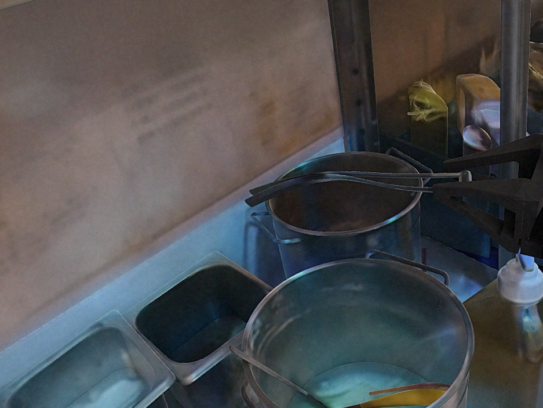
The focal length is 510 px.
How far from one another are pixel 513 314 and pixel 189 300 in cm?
40.9

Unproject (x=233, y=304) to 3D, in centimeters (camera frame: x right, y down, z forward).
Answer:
(-5.4, 14.5, 73.6)

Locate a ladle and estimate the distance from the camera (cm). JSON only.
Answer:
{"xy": [298, 389], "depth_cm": 51.0}

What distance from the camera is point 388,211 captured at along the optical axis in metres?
0.810

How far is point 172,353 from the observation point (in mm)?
708

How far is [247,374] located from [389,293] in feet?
0.656

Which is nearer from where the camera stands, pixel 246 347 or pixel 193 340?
pixel 246 347

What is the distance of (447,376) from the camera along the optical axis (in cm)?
56.4

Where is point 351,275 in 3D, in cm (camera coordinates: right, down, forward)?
(9.1, 8.2, 58.2)

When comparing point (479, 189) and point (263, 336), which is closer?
point (479, 189)

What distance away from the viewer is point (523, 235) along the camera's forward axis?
15.23 inches

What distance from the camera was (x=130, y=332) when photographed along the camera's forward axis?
2.019 ft

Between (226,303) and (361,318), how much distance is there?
215 mm

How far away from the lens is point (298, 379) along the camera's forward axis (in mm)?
629

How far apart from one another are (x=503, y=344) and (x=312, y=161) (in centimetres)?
39.4

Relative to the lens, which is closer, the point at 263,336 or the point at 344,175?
the point at 344,175

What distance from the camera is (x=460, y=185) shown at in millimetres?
406

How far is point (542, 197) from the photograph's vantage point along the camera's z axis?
358mm
